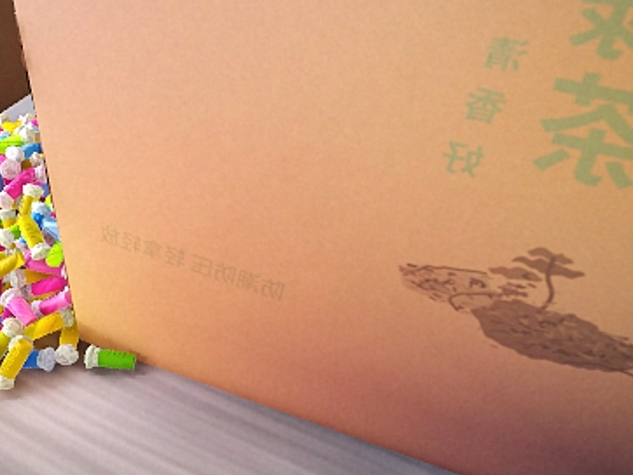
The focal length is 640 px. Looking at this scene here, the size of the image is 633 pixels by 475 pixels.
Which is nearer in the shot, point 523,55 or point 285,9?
point 523,55

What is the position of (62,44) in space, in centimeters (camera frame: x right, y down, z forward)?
(-21.2, -16.1, 51.3)

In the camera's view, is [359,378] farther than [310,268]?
Yes

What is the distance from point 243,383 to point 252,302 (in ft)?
0.409

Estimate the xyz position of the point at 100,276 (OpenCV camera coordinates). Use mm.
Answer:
(-232, 42, 675)

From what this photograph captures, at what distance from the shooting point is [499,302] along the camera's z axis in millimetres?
529

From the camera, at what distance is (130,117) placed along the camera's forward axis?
536 mm

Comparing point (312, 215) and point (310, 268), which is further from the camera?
point (310, 268)

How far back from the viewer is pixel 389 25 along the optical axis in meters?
0.423

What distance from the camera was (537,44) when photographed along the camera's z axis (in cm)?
40.3

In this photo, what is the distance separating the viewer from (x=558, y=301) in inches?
20.10

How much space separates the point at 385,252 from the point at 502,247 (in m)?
0.092

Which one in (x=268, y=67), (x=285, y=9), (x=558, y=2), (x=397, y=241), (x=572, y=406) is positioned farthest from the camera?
(x=572, y=406)

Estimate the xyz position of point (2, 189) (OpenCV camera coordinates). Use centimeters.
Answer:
(-42.0, -6.4, 82.8)

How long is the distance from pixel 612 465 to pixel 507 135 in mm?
335

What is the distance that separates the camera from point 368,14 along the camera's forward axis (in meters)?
0.423

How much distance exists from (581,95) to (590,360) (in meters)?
0.229

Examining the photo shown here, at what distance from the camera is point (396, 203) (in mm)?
504

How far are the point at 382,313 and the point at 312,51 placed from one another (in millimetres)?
243

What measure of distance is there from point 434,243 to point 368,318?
0.109 metres

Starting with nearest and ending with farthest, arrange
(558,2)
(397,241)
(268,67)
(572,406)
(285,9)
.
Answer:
(558,2)
(285,9)
(268,67)
(397,241)
(572,406)

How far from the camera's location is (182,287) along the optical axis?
0.642 metres

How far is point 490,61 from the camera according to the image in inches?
16.43
